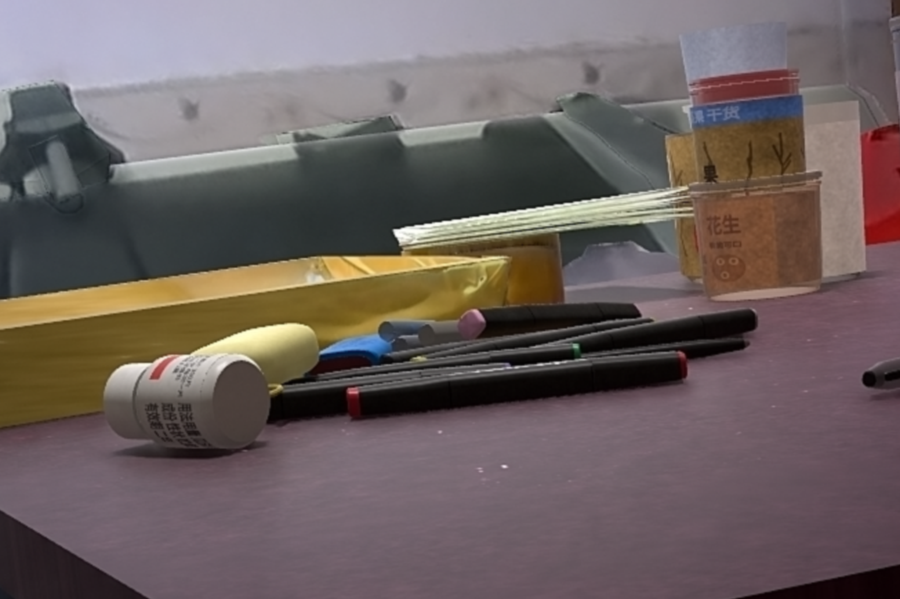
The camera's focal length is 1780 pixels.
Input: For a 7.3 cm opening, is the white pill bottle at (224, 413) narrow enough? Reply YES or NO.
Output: YES
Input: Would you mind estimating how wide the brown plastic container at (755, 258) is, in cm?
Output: Probably around 7.3 cm.
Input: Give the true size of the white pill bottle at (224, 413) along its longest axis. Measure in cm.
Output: Maybe 5.2 cm.
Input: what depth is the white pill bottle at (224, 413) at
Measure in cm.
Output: I'd say 66.9 cm.
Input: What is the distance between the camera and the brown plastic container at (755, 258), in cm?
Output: It's roughly 106.4 cm from the lens.
